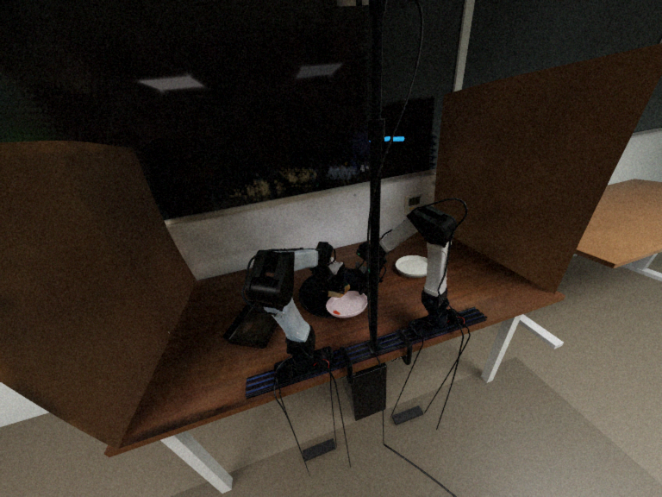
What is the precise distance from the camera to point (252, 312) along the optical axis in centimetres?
101.1

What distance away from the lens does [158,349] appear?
86.5 centimetres

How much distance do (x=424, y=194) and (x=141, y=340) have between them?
161.7 centimetres

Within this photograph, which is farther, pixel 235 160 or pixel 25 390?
pixel 235 160

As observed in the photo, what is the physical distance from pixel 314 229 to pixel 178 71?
0.927 metres

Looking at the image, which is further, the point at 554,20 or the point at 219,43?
the point at 554,20

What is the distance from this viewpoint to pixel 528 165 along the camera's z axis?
881 mm

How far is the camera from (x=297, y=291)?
1.122 meters

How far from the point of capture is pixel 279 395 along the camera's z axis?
688 millimetres

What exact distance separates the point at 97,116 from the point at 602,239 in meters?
2.548

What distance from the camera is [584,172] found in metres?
0.727

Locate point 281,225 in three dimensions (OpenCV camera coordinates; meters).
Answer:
(-0.292, -0.135, 1.293)

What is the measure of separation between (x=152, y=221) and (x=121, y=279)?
1.164 ft

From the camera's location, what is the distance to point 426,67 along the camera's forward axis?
1.143 meters

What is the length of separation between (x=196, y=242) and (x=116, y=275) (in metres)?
0.468

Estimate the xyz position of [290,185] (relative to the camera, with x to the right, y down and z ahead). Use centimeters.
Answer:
(-23.1, -35.8, 123.7)

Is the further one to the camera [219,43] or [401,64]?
[401,64]

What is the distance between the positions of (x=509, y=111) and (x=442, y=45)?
0.546 meters

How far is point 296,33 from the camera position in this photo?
95.3 cm

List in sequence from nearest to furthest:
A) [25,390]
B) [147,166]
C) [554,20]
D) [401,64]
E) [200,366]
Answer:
[25,390] < [200,366] < [147,166] < [401,64] < [554,20]

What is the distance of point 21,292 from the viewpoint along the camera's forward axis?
0.489 m

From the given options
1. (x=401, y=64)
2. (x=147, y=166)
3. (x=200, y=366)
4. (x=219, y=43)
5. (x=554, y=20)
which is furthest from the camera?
(x=554, y=20)

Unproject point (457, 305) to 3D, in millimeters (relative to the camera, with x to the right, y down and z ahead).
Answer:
(532, 241, 923)
